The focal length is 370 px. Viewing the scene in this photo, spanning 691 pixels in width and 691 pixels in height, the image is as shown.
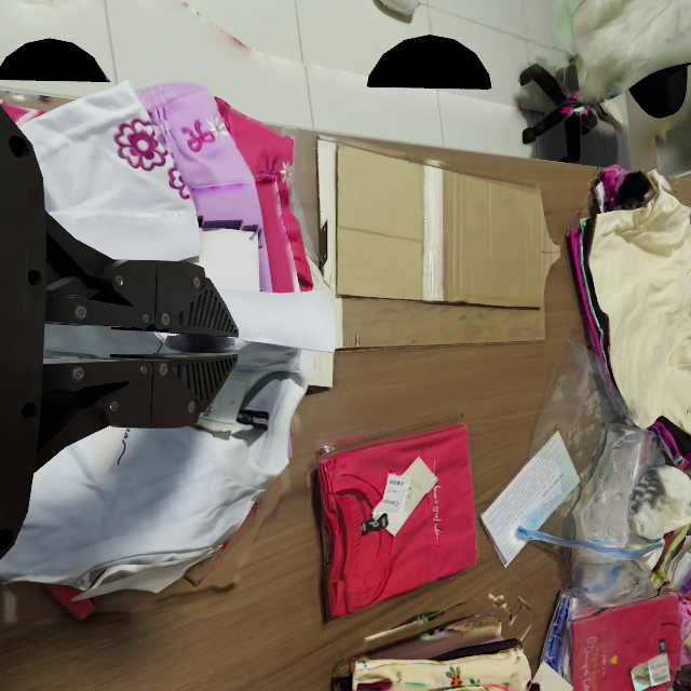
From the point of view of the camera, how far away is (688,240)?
0.72m

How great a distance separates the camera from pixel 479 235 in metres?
0.56

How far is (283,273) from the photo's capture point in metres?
0.39

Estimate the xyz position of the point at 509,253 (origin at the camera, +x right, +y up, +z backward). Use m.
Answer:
(0.258, 0.146, -0.580)

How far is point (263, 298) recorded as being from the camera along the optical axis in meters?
0.27

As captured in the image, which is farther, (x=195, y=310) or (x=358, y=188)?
(x=358, y=188)

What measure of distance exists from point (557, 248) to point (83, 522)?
2.393ft

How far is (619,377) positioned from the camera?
0.66 meters

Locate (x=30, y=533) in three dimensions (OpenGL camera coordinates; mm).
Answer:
(-232, -139, -271)

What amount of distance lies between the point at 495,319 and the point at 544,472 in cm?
27.3

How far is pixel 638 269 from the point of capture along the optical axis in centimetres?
69.6

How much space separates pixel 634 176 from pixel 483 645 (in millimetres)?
769

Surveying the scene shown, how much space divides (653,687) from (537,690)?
16.18 inches

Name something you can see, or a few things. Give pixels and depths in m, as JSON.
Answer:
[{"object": "bagged pink shirt", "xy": [414, 519], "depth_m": 0.474}, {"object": "brown cardboard sheet", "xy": [446, 327], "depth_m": 0.529}, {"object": "tan cardboard sheet", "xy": [465, 257], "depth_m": 0.543}, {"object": "crumpled clear plastic bag", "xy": [597, 570], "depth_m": 0.607}]

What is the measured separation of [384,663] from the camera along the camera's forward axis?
1.390 ft

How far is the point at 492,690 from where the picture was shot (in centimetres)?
39.7

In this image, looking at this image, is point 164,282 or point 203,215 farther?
point 203,215

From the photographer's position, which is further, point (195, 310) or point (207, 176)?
point (207, 176)
